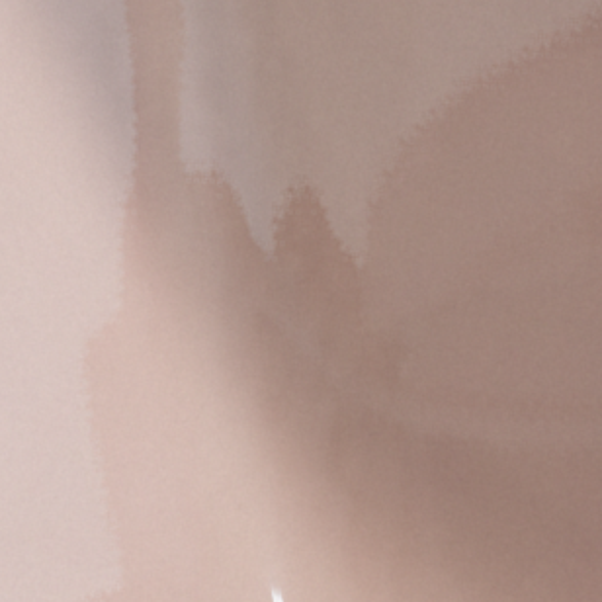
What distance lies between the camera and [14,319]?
52 millimetres

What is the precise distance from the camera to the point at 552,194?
0.04 meters

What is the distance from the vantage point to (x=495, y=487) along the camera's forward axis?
45mm

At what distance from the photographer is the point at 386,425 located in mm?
45

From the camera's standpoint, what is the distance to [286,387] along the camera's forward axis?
4.6cm

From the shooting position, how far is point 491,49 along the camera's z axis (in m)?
0.04

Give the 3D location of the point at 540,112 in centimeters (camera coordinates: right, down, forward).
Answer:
(0.7, -0.5, 4.2)

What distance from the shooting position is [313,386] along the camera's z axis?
0.149ft

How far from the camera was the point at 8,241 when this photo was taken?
51 mm

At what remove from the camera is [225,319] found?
4.6cm
